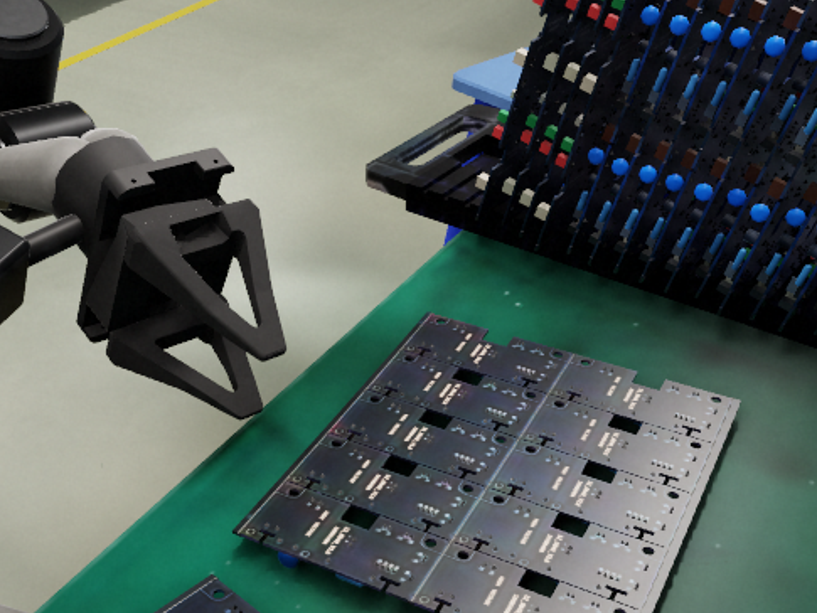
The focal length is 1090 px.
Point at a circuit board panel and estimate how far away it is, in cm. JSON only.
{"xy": [580, 581], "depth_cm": 44.3}
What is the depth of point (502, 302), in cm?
63.5
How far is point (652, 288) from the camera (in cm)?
63.9
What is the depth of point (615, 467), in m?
0.500
